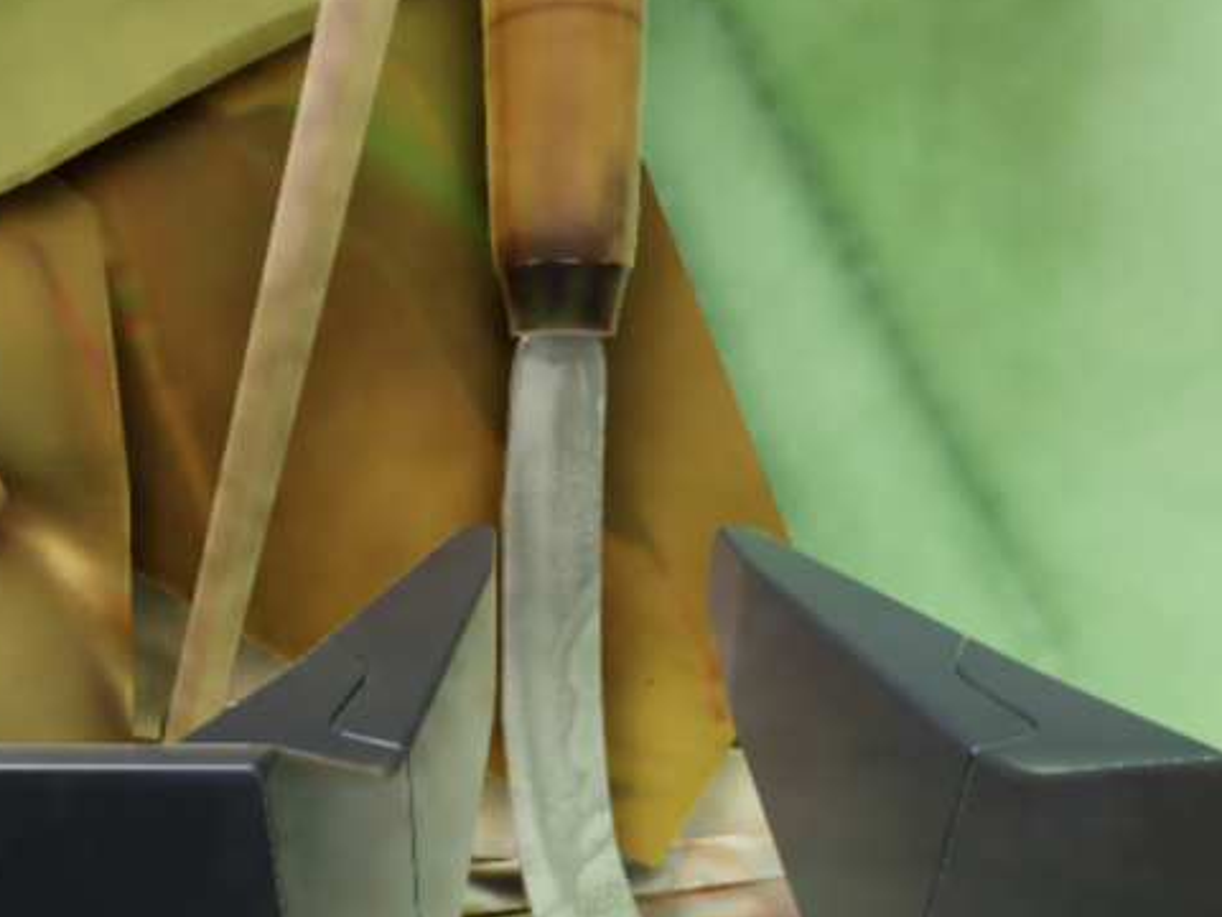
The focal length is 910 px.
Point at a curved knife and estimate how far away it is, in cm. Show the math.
Location: (591, 8)
Edge pixels: (494, 270), (631, 270)
Size in pixels = 631 - 494 = 137 px
Physical size ≈ 1.9 cm
Depth = focal length × physical size / size in pixels = 910 × 1.9 / 137 = 12.6 cm
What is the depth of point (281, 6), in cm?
12.6
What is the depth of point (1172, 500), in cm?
12.7
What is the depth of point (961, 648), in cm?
7.1
